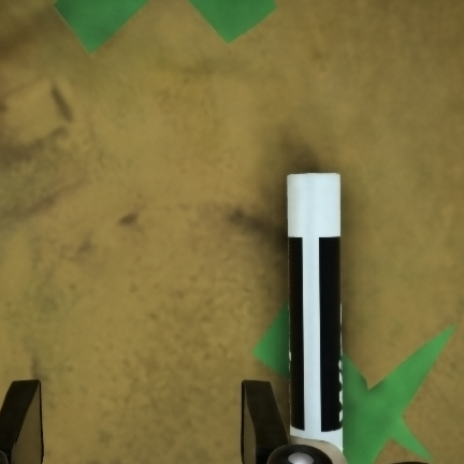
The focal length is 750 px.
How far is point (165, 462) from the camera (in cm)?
26.2
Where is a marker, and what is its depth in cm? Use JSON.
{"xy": [310, 373], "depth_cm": 24.4}
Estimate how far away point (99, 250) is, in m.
0.261
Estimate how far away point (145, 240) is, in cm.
26.1
